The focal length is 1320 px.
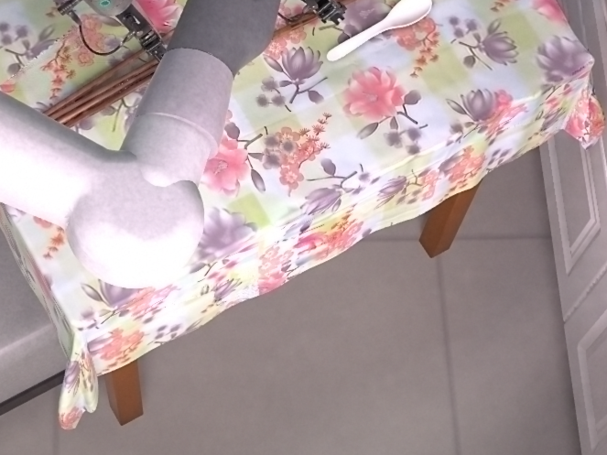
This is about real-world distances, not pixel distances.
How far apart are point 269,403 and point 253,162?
737mm

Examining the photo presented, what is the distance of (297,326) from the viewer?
2.368 meters

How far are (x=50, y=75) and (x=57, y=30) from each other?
0.221 ft

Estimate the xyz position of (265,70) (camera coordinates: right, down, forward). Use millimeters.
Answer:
(-49, -207, 1736)

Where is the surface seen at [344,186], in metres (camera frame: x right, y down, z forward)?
(0.053, -0.052, 1.679)

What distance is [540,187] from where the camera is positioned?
99.41 inches

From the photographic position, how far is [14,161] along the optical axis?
1194 mm

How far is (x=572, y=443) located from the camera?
2323 millimetres

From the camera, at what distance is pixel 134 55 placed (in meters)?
1.720

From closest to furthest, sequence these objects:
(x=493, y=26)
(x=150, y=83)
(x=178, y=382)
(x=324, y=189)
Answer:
1. (x=150, y=83)
2. (x=324, y=189)
3. (x=493, y=26)
4. (x=178, y=382)

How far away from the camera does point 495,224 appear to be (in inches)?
97.80

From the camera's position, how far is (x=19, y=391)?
85.01 inches

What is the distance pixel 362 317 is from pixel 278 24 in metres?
0.771

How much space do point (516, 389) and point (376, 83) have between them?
0.830 metres

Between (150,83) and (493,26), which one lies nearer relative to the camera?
(150,83)

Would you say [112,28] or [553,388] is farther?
[553,388]

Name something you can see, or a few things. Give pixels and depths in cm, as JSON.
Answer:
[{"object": "white spoon", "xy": [416, 9], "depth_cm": 178.1}]

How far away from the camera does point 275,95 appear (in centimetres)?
172.2
